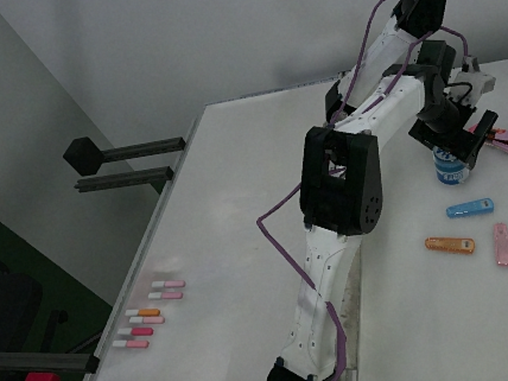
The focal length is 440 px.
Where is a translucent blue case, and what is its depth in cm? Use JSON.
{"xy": [462, 210], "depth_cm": 85.3}
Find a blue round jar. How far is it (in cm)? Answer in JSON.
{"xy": [446, 172], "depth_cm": 89.0}
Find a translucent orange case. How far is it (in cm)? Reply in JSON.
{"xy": [453, 243], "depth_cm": 81.3}
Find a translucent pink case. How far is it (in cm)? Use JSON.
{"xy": [503, 243], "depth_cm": 78.0}
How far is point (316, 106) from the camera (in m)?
1.249
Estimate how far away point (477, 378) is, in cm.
66.6
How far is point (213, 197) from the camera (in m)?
1.136
